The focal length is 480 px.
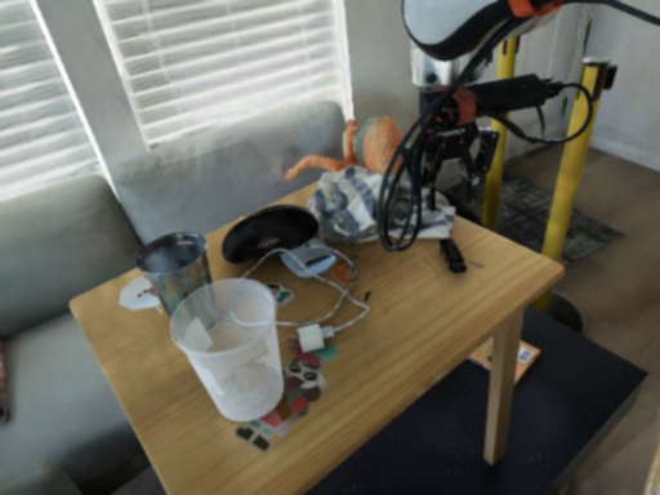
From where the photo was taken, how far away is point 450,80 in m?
0.579

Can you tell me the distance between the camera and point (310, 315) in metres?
0.700

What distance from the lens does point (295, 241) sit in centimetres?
77.9

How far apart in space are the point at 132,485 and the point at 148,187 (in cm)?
88.0

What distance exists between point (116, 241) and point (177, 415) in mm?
1133

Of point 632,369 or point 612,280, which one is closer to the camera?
point 632,369

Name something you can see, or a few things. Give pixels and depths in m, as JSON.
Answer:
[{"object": "white charging cable", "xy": [330, 333], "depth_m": 0.642}, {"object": "black oval case", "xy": [289, 221], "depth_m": 0.760}, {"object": "yellow post", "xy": [575, 154], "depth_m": 1.444}, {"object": "black toy vehicle", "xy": [455, 262], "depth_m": 0.737}]

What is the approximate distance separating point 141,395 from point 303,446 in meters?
0.229

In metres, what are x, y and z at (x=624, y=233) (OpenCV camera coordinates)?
(1.366, -0.063, 2.239)

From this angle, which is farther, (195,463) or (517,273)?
(517,273)

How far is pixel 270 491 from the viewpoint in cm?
50.0

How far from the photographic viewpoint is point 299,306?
71.8 cm

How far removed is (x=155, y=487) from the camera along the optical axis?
1.081 meters

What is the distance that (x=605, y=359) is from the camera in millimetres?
1226

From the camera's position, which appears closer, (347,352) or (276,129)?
(347,352)

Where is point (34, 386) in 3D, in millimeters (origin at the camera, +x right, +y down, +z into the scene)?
(-804, 377, 1312)

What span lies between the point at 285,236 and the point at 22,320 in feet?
3.805

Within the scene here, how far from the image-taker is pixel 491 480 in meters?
1.015
